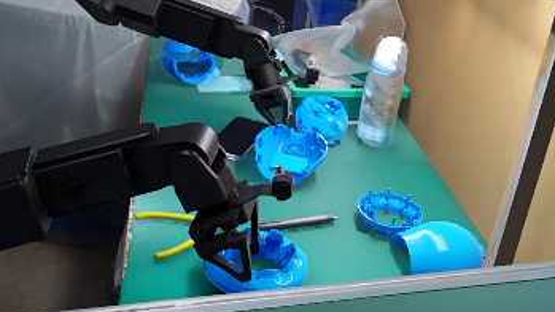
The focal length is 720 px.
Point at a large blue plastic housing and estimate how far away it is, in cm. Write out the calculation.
Location: (277, 148)
Edge pixels: (256, 150), (324, 158)
Apparent span = sqrt((324 - 256)**2 + (158 - 150)**2) = 68 px
Physical span ~ 13.0 cm
Distance = focal length * physical span / apparent span = 720 * 13.0 / 68 = 137.6 cm
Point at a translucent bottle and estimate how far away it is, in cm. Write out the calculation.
Location: (384, 96)
Edge pixels: (371, 146), (385, 76)
Apparent span = sqrt((385 - 371)**2 + (146 - 76)**2) = 71 px
Physical span ~ 15.2 cm
Distance = focal length * physical span / apparent span = 720 * 15.2 / 71 = 154.1 cm
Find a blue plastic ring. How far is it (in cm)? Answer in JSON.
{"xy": [406, 210], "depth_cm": 125.0}
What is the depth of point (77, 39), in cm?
199.3
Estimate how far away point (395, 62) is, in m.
1.425
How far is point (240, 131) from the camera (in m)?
1.439
